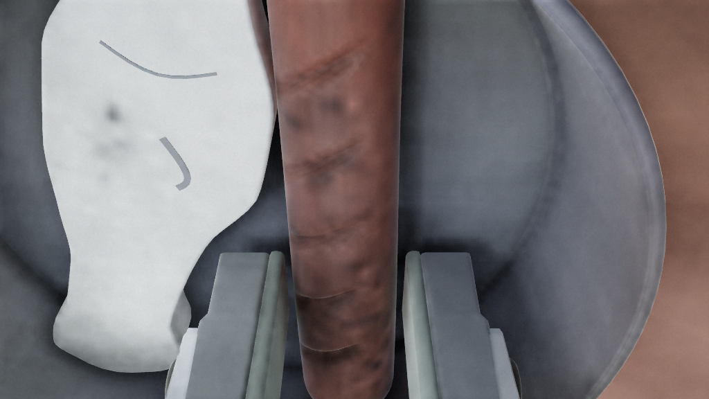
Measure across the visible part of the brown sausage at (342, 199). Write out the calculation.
True size ≈ 1.9 cm
Opposite edges: (286, 199), (398, 199)
Apparent size = 398 - 286 = 112 px
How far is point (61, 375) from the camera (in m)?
0.123
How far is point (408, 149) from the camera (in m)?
0.109
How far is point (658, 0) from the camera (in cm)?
9.9
